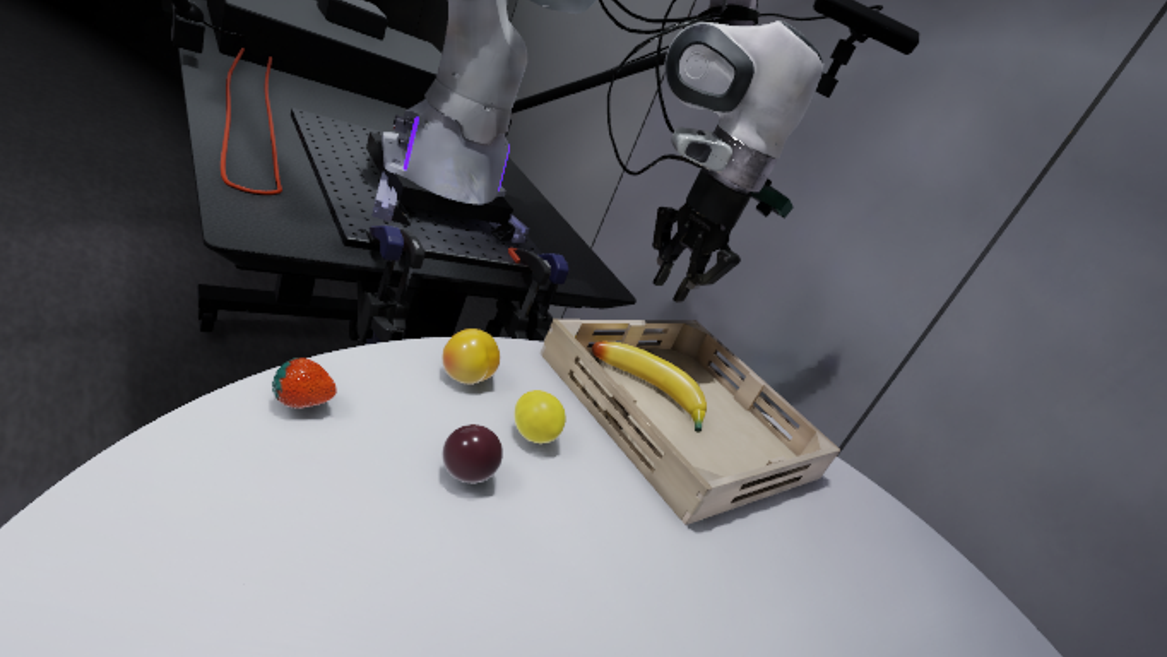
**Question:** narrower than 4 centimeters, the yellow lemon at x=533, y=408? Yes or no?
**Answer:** No

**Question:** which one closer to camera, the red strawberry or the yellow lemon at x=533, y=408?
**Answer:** The red strawberry, by the look of it.

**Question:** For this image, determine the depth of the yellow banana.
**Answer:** The depth is 83.3 centimeters.

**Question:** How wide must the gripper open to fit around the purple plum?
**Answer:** Close to 5.2 centimeters.

